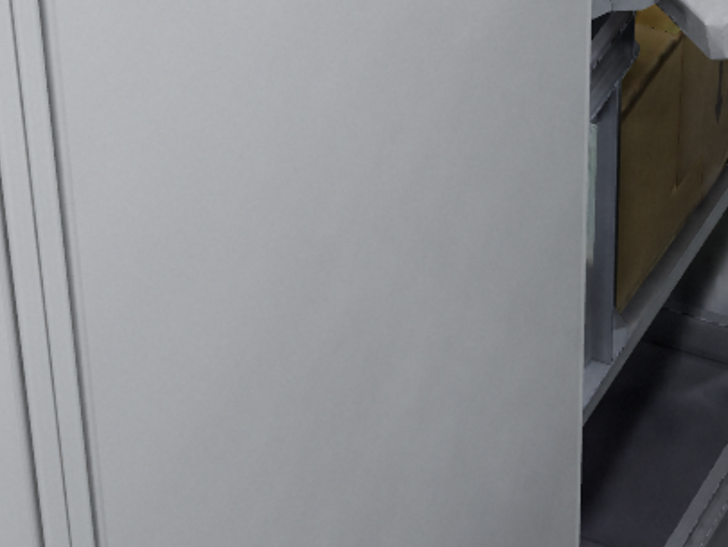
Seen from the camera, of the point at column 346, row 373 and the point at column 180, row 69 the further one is the point at column 346, row 373.
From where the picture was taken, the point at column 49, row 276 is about 1.54 m away.
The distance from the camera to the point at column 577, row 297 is 2.28 m.
